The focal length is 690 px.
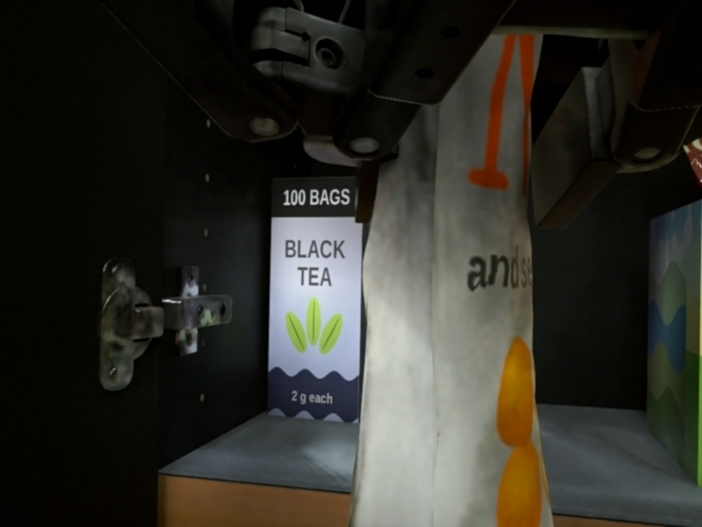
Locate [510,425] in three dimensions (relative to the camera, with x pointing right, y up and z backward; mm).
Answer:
(34, -34, -146)

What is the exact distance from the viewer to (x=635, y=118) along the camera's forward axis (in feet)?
0.382

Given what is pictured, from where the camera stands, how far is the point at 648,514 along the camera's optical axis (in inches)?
12.03

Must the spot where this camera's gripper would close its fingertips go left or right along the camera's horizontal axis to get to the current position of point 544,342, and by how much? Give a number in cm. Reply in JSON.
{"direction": "right", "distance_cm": 13.0}

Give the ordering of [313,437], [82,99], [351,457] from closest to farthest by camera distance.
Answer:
1. [82,99]
2. [351,457]
3. [313,437]

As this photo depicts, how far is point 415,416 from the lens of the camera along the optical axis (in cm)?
13.5

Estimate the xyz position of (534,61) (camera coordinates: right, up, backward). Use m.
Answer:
(0.039, 0.043, -0.148)

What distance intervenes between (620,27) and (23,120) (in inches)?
9.30

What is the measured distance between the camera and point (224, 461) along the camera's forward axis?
372mm

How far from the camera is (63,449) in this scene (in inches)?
11.26

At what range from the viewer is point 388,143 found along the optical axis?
12.5 centimetres

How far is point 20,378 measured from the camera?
0.267 metres

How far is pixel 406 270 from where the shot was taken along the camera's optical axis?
13.4 cm

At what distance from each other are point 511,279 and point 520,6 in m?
0.064

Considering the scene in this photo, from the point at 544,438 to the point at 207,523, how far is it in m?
0.220

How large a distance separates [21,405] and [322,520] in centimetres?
14.5

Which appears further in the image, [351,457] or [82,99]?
[351,457]

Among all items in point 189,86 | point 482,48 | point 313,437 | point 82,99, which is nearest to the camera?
point 189,86

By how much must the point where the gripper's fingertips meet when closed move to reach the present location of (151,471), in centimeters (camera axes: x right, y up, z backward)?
(-12.4, -12.0, -15.8)

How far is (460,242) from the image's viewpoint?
0.436 ft

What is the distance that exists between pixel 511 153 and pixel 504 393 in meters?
0.049

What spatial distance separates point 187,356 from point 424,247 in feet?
0.921

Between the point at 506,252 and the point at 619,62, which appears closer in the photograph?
the point at 619,62

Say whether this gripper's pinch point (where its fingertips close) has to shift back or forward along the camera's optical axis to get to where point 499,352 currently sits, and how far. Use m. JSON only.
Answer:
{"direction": "back", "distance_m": 0.034}

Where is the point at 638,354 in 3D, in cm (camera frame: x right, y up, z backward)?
(22.6, -7.2, -54.7)

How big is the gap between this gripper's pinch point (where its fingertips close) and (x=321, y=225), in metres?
0.312

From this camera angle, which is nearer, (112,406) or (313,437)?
(112,406)
